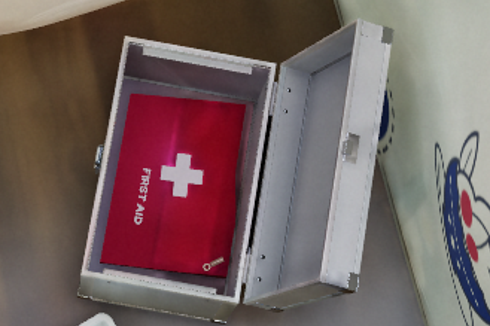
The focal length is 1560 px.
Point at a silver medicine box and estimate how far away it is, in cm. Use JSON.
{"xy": [325, 94], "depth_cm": 156.0}
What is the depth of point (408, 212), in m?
1.637
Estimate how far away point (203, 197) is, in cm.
167.2
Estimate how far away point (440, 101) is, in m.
1.458
